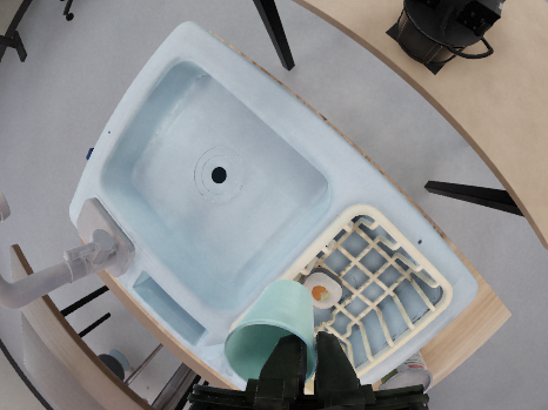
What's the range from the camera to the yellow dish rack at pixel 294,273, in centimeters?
21
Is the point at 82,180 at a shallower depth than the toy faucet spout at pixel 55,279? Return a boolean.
false
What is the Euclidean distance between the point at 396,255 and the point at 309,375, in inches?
7
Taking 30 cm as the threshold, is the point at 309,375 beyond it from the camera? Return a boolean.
false
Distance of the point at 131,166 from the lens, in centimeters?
29
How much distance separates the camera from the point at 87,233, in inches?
10
